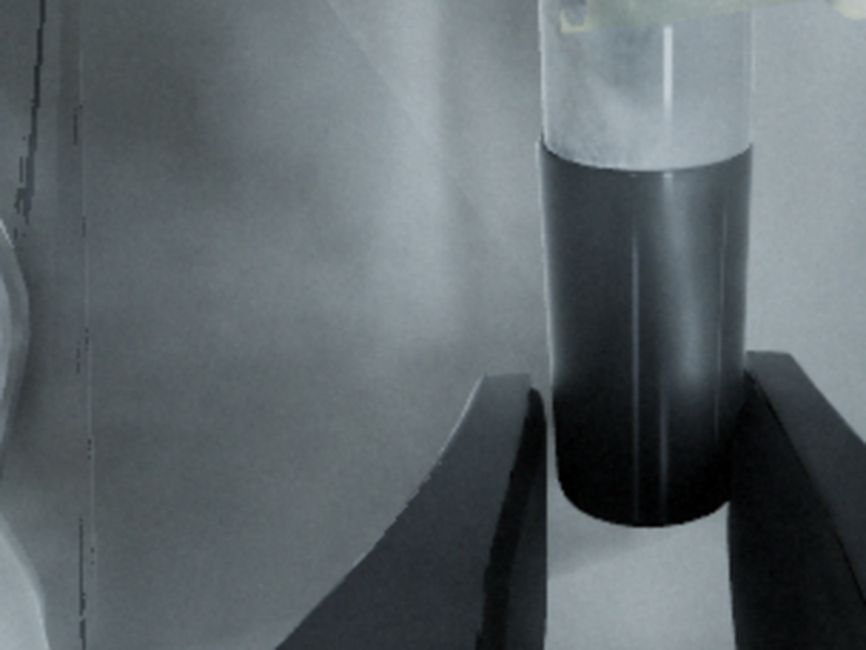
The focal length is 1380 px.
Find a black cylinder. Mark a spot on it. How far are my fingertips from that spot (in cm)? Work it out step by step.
Where the fingertips would meet: pixel (640, 438), depth ≈ 12.6 cm
Black cylinder: pixel (628, 235), depth ≈ 9.8 cm
Ahead = object depth − fingertip depth = 9.8 − 12.6 = -2.8 cm
Right of the fingertips ≈ -0.2 cm
Down from the fingertips ≈ -1.9 cm
Total distance = √(ahead² + right² + down²) = √((-2.8)² + (-0.2)² + (-1.9)²) = 3.4 cm
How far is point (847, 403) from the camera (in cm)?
14.4
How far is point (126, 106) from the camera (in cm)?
11.7
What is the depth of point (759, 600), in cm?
10.1
